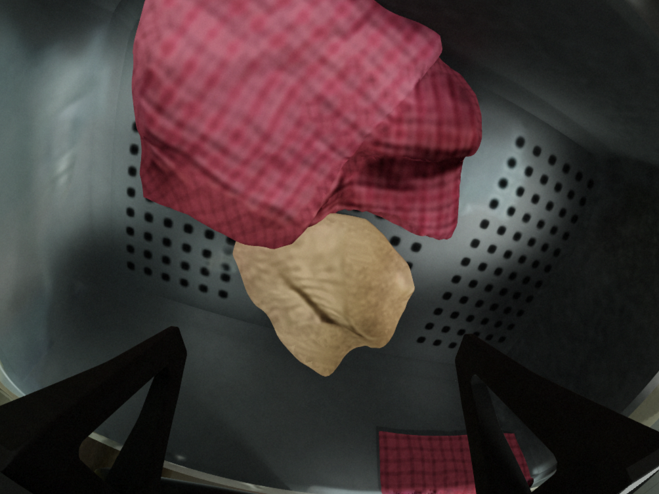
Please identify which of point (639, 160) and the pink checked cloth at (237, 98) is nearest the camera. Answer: The pink checked cloth at (237, 98)
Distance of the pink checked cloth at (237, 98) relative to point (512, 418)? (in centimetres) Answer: Around 25.3cm
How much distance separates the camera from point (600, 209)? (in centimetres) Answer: Around 15.3cm
